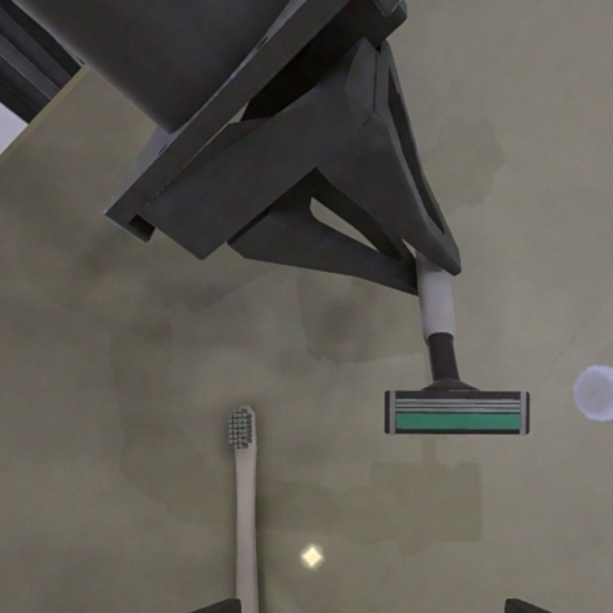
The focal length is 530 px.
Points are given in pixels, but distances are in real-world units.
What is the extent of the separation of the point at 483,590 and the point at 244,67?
235mm

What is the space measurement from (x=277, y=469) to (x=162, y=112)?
180 mm

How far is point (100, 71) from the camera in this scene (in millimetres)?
150

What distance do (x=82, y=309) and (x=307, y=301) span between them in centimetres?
12.6

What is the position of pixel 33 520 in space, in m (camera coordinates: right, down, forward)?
(-0.141, 0.114, 0.293)

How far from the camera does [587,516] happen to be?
228 millimetres

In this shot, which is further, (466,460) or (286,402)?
(286,402)

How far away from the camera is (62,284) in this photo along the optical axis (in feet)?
1.059

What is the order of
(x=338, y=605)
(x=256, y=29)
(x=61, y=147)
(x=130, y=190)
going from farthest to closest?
(x=61, y=147), (x=338, y=605), (x=130, y=190), (x=256, y=29)

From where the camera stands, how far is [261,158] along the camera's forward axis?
0.485 feet

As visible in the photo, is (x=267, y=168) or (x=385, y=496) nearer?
(x=267, y=168)

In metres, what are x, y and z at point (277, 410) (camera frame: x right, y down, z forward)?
(-0.014, 0.055, 0.277)

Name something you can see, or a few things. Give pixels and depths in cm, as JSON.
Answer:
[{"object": "blade cartridge", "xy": [399, 419], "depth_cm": 13.5}, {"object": "toothbrush", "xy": [239, 420], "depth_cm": 26.4}]

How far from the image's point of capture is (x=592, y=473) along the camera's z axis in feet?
0.763

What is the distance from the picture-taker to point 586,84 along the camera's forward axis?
0.921 feet

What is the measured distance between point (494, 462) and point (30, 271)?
0.902 ft

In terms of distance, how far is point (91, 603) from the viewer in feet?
0.902

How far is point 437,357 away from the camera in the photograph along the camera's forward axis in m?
0.161
